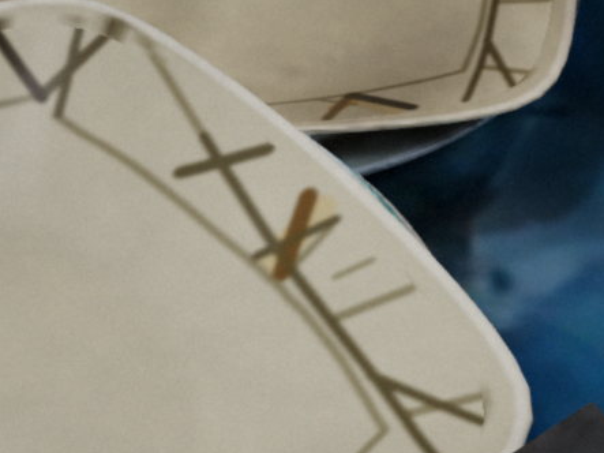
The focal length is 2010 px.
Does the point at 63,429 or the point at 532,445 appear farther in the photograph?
the point at 63,429

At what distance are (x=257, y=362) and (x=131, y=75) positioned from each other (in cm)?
9.6

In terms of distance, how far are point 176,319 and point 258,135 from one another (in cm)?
5.2

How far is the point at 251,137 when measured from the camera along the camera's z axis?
488 mm

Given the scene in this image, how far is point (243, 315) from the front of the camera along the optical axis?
46.1 cm

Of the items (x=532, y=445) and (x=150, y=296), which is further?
(x=150, y=296)

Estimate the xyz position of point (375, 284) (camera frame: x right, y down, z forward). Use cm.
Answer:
(1.7, 1.3, 45.1)

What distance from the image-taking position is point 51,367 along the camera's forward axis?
0.46 metres

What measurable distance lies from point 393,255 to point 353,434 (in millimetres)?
47

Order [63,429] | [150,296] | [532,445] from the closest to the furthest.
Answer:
[532,445] < [63,429] < [150,296]

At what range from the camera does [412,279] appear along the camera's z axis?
0.45 metres

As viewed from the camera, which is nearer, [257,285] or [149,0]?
[257,285]

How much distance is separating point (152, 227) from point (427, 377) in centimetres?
9.0

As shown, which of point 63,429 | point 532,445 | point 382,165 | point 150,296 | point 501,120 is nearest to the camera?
point 532,445

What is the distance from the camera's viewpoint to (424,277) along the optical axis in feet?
1.47

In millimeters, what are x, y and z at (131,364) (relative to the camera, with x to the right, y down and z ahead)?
(-39, 32, 457)

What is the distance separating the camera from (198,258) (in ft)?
1.56

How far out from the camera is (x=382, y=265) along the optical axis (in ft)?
1.49

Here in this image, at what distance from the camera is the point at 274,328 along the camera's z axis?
0.46 metres

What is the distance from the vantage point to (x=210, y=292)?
46.9 cm

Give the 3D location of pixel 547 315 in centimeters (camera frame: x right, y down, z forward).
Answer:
(6.9, 2.5, 56.2)

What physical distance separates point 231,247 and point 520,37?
0.16 meters

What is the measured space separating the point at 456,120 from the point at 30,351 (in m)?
0.16
